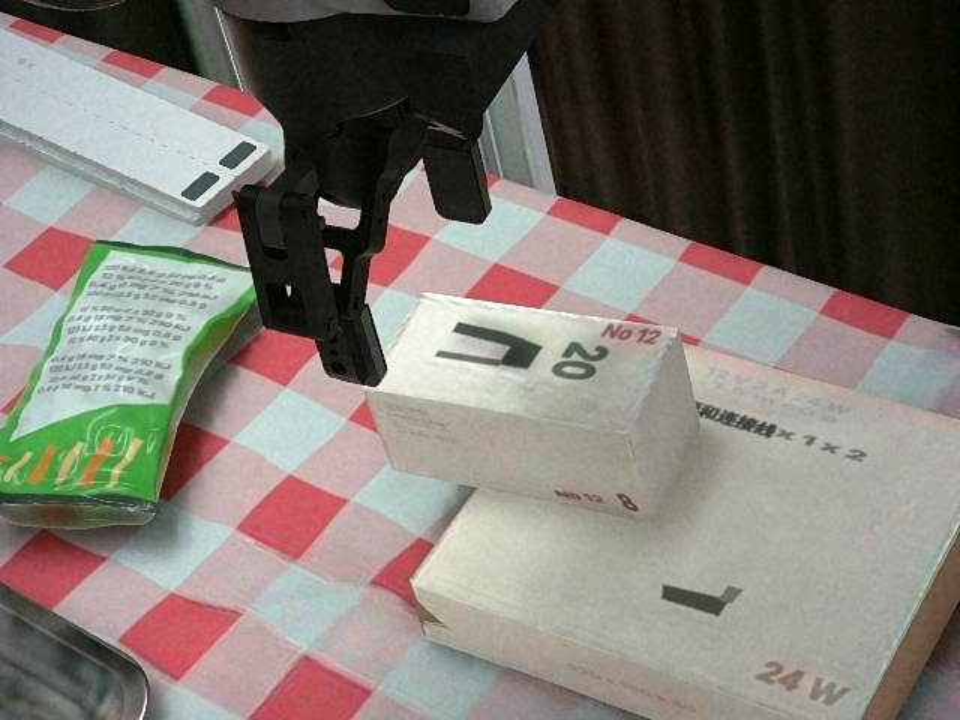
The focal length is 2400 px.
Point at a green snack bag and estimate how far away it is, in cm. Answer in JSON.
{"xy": [138, 311], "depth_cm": 114.8}
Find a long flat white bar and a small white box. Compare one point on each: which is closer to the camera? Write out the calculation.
Long flat white bar: pixel (185, 180), depth ~ 125.4 cm
Small white box: pixel (492, 399), depth ~ 98.2 cm
Comparison: 98.2 < 125.4
Closer to the camera: small white box
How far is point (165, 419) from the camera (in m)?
1.099
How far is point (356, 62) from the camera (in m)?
0.794
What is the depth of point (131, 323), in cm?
113.8
